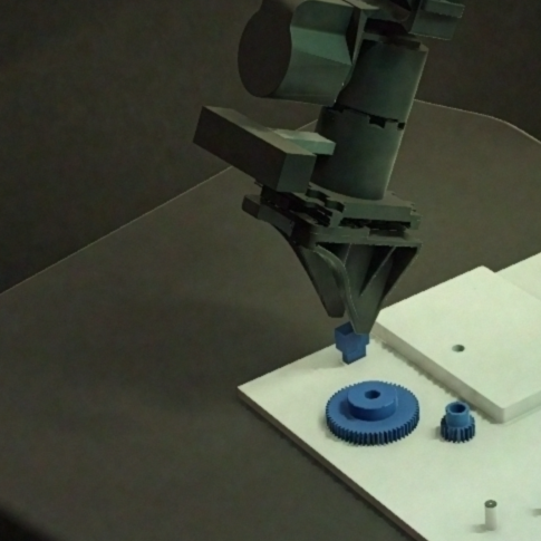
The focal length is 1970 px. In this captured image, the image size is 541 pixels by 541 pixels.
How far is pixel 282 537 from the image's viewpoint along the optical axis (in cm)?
123.4

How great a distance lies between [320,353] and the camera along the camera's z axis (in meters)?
1.394

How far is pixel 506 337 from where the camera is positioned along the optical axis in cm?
136.9

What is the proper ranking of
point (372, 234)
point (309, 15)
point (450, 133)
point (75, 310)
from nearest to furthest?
point (309, 15)
point (372, 234)
point (75, 310)
point (450, 133)

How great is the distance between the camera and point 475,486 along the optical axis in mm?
1250

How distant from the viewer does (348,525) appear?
4.063 feet

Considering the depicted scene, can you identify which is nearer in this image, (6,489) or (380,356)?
(6,489)

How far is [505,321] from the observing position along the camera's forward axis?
1386mm

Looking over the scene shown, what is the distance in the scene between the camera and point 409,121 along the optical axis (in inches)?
67.14

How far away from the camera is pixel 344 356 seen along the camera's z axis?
54.29 inches

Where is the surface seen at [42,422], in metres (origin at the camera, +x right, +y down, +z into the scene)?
(-0.157, 0.104, 1.360)

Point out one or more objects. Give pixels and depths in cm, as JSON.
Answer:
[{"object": "small blue gear", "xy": [456, 428], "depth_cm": 128.7}]

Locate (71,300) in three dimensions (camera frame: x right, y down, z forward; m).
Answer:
(-0.149, 0.023, 1.489)

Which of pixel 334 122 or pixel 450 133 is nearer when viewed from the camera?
pixel 334 122

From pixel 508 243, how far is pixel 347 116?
0.945 feet

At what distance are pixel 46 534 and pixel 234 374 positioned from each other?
205 mm

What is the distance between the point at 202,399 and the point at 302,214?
0.166 meters

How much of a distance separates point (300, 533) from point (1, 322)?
33.9cm
